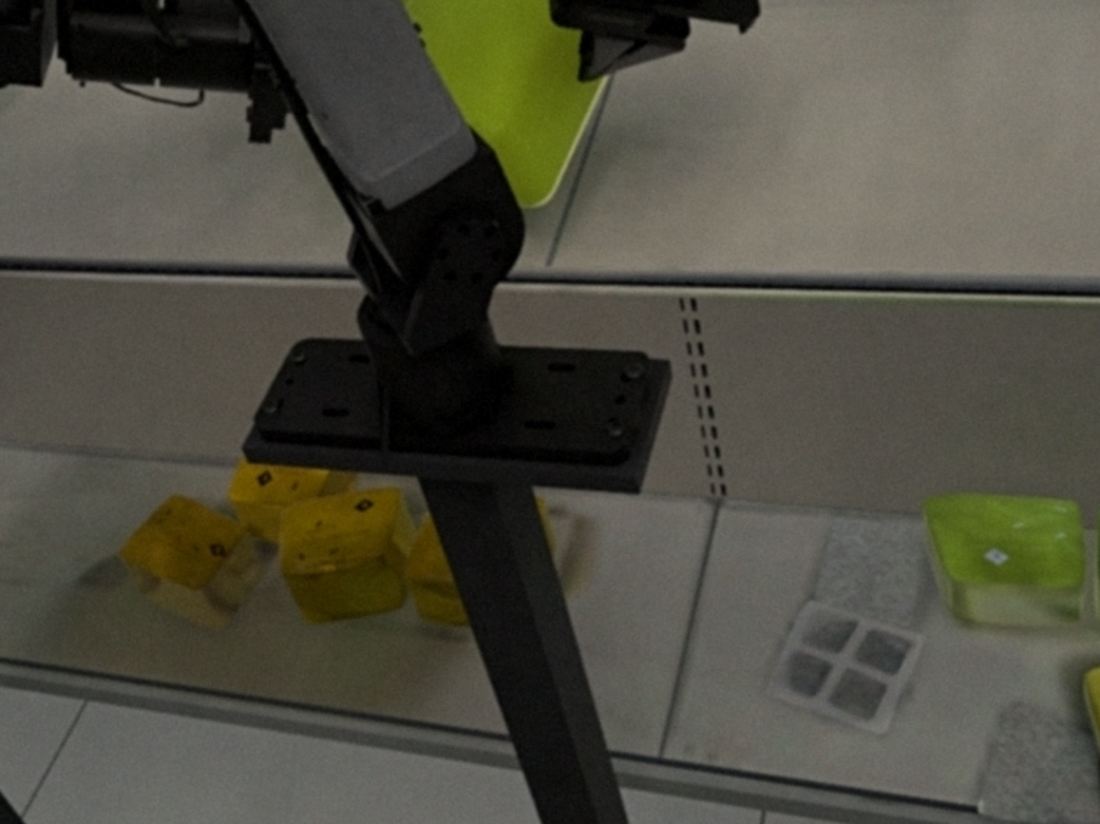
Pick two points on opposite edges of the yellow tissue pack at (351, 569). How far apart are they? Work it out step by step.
Actual size ~ 11.2 cm
Opposite edges: (339, 494), (359, 617)
Size in the image = sqrt((359 - 339)**2 + (617 - 494)**2) = 125 px
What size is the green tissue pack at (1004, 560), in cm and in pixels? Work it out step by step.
Actual size ~ 11.9 cm
Opposite edges: (929, 560), (1085, 560)
Size in the image = 1085 - 929 = 156 px
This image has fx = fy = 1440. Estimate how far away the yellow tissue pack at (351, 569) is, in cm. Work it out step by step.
Distance from the camera = focal length * actual size / size in the image = 1440 * 11.2 / 125 = 129.0 cm
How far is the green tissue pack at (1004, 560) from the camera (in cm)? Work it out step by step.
Distance from the camera = focal length * actual size / size in the image = 1440 * 11.9 / 156 = 109.8 cm
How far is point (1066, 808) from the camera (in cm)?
102.1
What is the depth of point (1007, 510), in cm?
115.3
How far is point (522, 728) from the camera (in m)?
0.89
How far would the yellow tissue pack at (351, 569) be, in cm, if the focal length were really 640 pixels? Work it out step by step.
Distance from the camera = focal length * actual size / size in the image = 640 * 11.2 / 125 = 57.3 cm
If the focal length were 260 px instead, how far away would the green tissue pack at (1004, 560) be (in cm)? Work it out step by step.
Distance from the camera = focal length * actual size / size in the image = 260 * 11.9 / 156 = 19.8 cm
